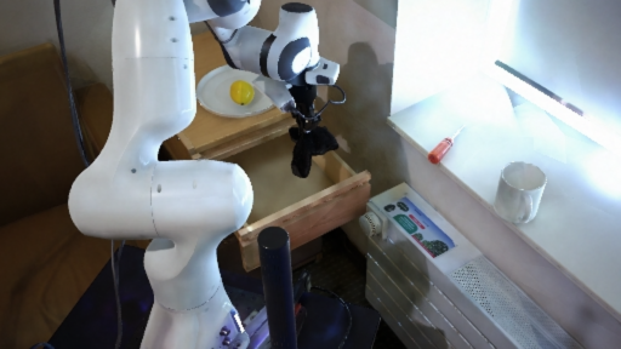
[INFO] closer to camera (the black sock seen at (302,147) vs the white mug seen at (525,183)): The white mug.
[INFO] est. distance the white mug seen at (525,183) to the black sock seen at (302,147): 0.55 m.
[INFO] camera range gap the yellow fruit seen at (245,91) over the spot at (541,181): 0.40 m.
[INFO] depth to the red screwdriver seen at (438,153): 1.40 m.
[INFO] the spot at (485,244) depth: 1.41 m.
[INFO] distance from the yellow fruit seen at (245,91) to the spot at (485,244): 0.76 m.
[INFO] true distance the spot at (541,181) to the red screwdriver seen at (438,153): 0.25 m.
